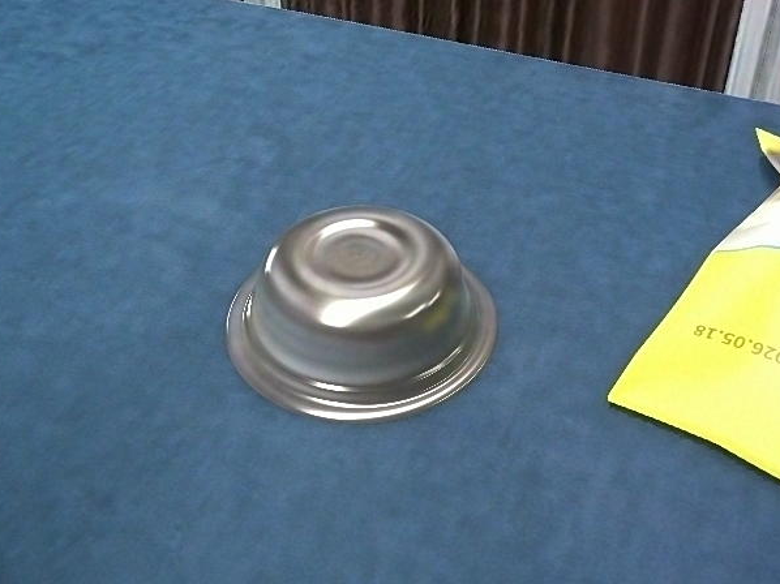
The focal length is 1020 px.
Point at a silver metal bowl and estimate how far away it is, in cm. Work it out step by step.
Pixel: (333, 353)
Edges: (268, 399), (451, 246)
Size in pixels = √((451 − 268)² + (399 − 246)²) = 239 px
Actual size ≈ 11.4 cm
Distance from the camera = focal length × actual size / size in pixels = 1020 × 11.4 / 239 = 48.7 cm
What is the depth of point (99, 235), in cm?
58.0
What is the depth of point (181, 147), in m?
0.650
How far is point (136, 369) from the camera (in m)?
0.495
